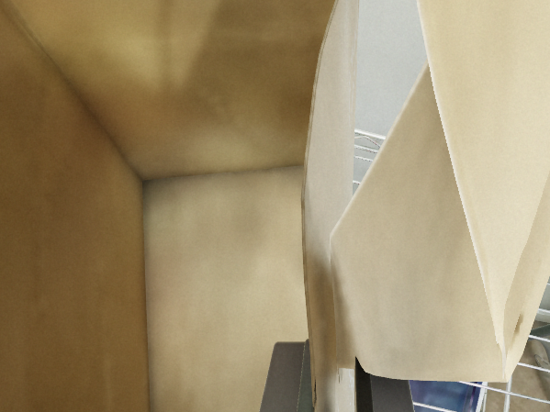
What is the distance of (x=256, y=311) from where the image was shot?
1.335ft

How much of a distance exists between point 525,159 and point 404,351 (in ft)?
0.084

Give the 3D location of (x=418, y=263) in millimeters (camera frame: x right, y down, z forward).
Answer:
(11, 4, 34)

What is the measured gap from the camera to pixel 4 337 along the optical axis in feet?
0.760

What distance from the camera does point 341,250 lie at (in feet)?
0.192

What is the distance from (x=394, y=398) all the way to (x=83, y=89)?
0.333m

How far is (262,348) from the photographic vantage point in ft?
1.291

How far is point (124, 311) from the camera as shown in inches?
14.68

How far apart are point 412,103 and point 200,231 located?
41.4cm

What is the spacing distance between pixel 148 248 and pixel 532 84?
0.439m

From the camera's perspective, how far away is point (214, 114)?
376 mm

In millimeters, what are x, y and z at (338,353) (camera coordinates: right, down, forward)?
(11, 25, 74)

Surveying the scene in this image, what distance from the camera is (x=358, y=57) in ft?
1.969

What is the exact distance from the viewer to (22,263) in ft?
0.841

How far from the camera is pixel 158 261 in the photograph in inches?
17.01

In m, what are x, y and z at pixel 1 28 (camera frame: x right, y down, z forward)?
(-0.130, -0.084, 0.272)

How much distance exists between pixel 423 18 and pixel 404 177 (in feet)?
0.053
